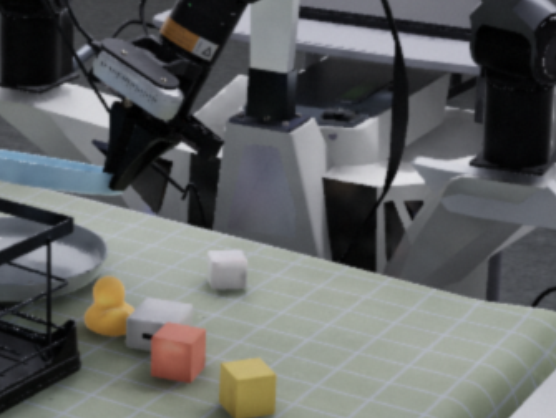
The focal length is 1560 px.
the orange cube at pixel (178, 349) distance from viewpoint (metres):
1.3
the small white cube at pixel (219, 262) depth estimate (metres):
1.5
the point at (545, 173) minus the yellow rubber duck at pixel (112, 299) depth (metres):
0.3
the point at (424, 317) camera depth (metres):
1.4
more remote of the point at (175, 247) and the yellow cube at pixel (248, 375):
point at (175, 247)
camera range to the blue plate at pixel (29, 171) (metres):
1.4
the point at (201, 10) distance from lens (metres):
1.3
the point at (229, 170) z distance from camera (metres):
1.9
